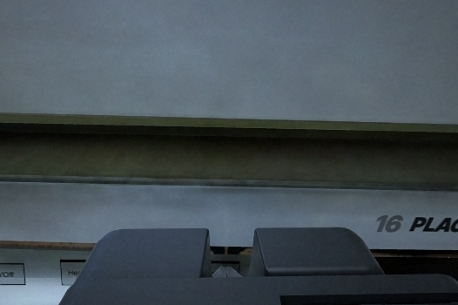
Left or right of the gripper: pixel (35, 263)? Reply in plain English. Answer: Compared with the jaws, pixel (35, 263) is off to the left.
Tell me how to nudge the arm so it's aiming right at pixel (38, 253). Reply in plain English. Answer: To face pixel (38, 253) head-on, the hand should translate 0.103 metres to the left and 0.011 metres up.
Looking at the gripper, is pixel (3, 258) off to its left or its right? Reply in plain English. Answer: Measured against the claw, pixel (3, 258) lies left.
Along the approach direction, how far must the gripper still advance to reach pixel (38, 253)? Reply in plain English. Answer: Moving straight along its axis, the tool tip reaches the level of pixel (38, 253) after 0.007 metres.
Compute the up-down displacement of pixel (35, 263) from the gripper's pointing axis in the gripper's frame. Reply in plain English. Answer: Aligning the fingers with pixel (35, 263), as seen in the wrist camera, takes a vertical move of 0.005 metres up.
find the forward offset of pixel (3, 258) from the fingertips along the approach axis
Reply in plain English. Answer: The approach depth from the fingertips to pixel (3, 258) is about 0.006 metres.
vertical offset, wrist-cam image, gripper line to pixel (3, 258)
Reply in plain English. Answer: In the eye-in-hand camera, the up/down gap between the gripper's aim and pixel (3, 258) is 0.008 metres up.
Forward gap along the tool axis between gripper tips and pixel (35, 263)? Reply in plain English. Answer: In the pointing direction, the distance still to close between the jaws and pixel (35, 263) is 0.006 metres.
